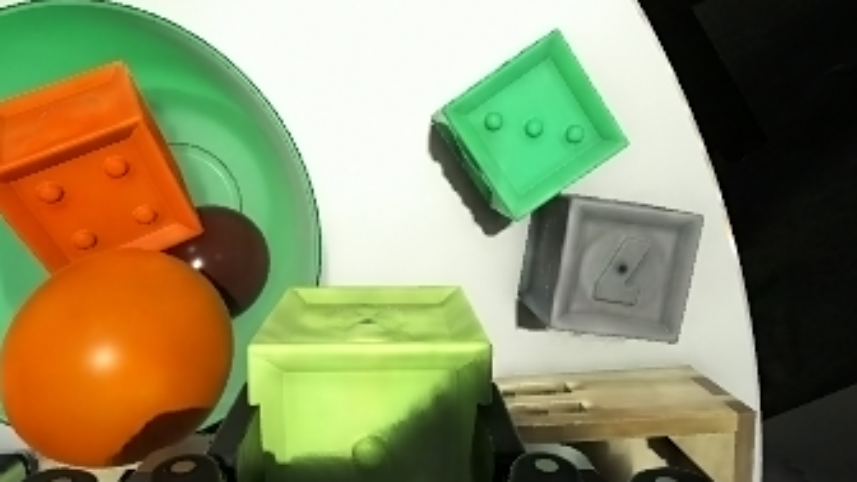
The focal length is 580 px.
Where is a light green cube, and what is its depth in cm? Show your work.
Position in the image: (376, 447)
Edges: (260, 424), (473, 424)
Apparent size = 473 - 260 = 213 px
Physical size ≈ 4.8 cm
Distance = focal length * physical size / apparent size = 580 * 4.8 / 213 = 13.1 cm
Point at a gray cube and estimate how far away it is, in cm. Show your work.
Position in the image: (608, 289)
Edges: (525, 253), (690, 282)
Apparent size = sqrt((690 - 525)^2 + (282 - 253)^2) = 168 px
Physical size ≈ 7.3 cm
Distance = focal length * physical size / apparent size = 580 * 7.3 / 168 = 25.2 cm
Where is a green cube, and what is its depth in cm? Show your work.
Position in the image: (534, 110)
Edges: (493, 71), (571, 185)
Apparent size = sqrt((571 - 493)^2 + (185 - 71)^2) = 138 px
Physical size ≈ 5.4 cm
Distance = focal length * physical size / apparent size = 580 * 5.4 / 138 = 22.7 cm
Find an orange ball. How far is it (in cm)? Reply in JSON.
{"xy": [156, 330], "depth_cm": 17.1}
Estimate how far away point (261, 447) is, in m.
0.130
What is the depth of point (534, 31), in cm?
27.0
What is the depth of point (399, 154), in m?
0.278
